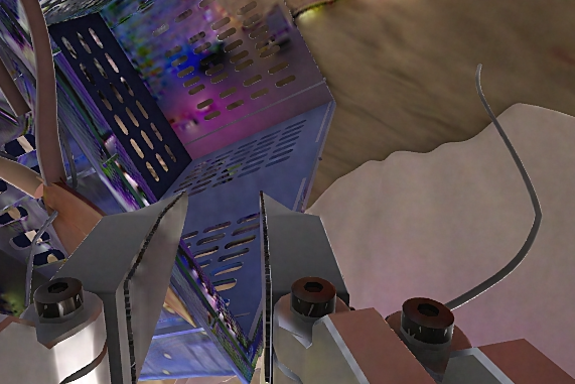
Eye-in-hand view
How far do you have to raise or lower the gripper, in its own frame, to point straight at the thin grey strand at (515,263)? Measure in inches. Roughly is fine.
Shift 3 in down to line up.
offset fingertips→the brown scissors at (82,216), gripper frame, all three axes
Measure in inches. Roughly is fine.
Roughly 3 in to the left, 2 in down and 3 in forward.
Along the approach axis, how far is the thin grey strand at (515,263) ahead of the jaws? Measure in inches. Roughly is fine.
4 in or so.
Is it a move to the right to line the TCP up with the thin grey strand at (515,263)? Write 1 for yes and 0 for no.
1
in my own camera frame should I move up or down so I'm pointing straight at the spot at pixel (248,350)
Looks like down.
Tell me the along-axis distance from the gripper's tips to the blue plastic crate at (116,179). Measure in inches. Roughly is fine.
Approx. 3 in.
